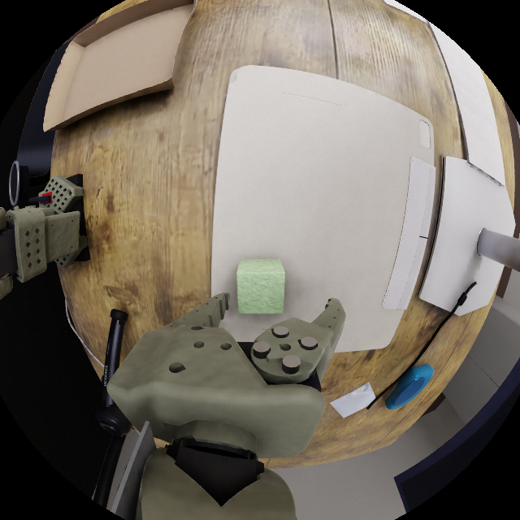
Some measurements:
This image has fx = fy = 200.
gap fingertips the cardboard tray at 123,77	265 mm
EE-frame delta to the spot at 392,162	128 mm right / 109 mm up / 37 mm forward
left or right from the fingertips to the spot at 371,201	right
